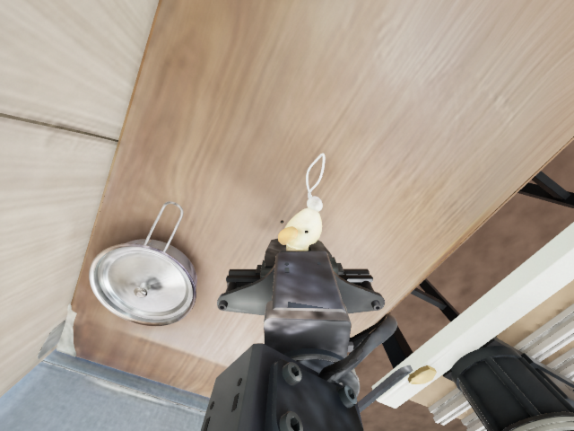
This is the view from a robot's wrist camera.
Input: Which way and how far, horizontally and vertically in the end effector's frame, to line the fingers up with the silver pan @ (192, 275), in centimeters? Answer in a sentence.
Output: The gripper should go 11.0 centimeters left and 4.6 centimeters down.
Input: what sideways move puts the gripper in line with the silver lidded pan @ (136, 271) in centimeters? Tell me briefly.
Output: From here, 16.3 centimeters left.
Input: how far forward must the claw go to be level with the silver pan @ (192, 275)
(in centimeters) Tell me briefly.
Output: About 2.3 centimeters, forward only.
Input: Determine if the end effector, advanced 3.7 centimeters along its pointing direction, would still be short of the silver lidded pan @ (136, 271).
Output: Nope
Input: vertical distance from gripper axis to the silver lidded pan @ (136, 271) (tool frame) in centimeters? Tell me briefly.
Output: 3.7 centimeters down in the tool frame.
